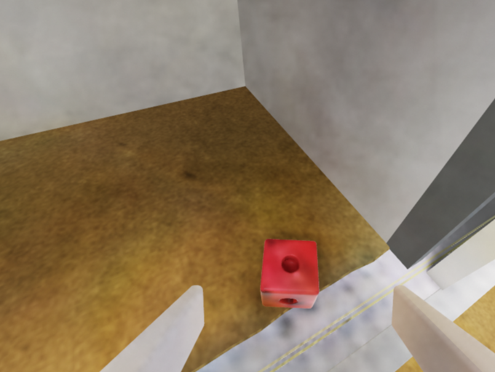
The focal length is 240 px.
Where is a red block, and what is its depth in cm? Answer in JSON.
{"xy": [295, 279], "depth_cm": 13.9}
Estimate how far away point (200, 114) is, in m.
0.301
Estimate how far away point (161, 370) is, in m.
0.063
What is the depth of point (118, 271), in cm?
17.3
